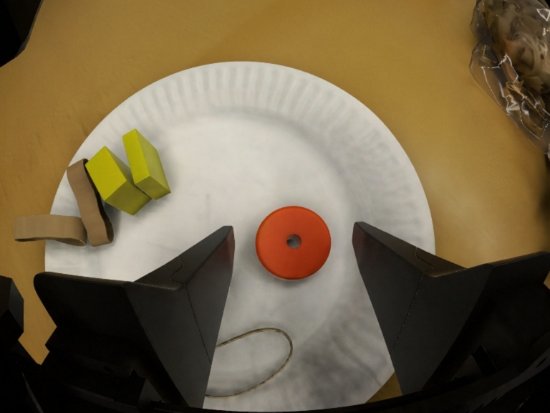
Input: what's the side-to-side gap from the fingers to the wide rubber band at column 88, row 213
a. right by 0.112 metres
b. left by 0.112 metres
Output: b.
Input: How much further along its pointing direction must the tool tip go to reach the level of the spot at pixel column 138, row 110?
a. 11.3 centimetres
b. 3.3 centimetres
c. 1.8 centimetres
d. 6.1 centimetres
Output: d.
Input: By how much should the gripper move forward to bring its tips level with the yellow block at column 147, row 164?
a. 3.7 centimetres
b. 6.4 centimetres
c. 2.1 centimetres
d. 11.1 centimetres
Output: c.
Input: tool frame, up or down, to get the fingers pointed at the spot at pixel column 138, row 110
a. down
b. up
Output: b.
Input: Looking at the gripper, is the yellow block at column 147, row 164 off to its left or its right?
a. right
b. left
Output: b.
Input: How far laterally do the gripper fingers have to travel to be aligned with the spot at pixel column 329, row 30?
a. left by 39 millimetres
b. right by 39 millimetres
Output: b.
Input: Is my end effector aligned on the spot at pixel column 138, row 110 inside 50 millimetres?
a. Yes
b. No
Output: b.
